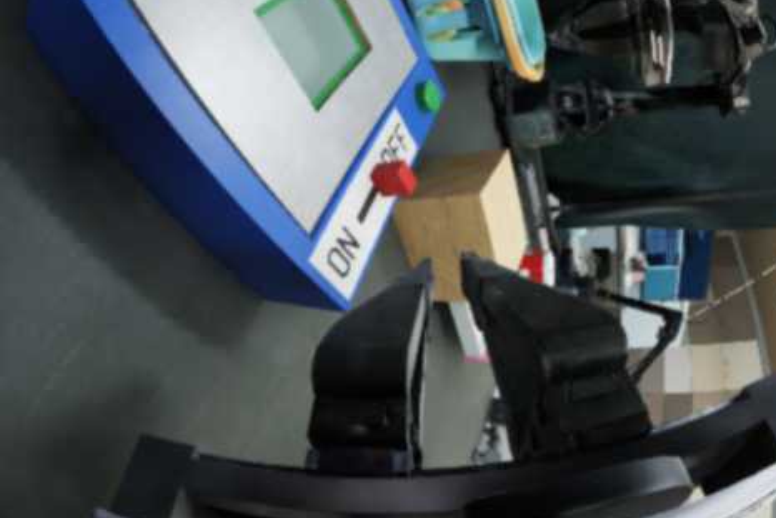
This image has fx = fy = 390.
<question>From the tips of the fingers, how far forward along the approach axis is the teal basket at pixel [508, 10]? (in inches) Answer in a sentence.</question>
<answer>The fingertips would draw level with the teal basket at pixel [508, 10] after a forward move of 10.4 in.</answer>
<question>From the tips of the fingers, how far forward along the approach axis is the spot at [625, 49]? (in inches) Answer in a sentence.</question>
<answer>The fingertips would draw level with the spot at [625, 49] after a forward move of 8.2 in.</answer>
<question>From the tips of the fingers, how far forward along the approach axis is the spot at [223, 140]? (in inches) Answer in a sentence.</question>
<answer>The fingertips would draw level with the spot at [223, 140] after a forward move of 0.4 in.</answer>
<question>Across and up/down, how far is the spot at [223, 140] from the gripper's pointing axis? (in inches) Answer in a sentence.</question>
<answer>To line the gripper up with the spot at [223, 140] in its own frame, it should move 3.4 in to the left and 2.0 in up.</answer>
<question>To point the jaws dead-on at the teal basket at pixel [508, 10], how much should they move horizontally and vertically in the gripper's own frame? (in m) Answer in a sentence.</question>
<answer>The alignment correction needed for the teal basket at pixel [508, 10] in the gripper's own frame is 0.080 m to the right and 0.099 m up.</answer>
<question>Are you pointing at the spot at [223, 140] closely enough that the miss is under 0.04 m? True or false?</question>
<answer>false</answer>
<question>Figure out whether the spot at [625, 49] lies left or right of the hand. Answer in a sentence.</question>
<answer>In this image, the spot at [625, 49] sits on the gripper's right.</answer>
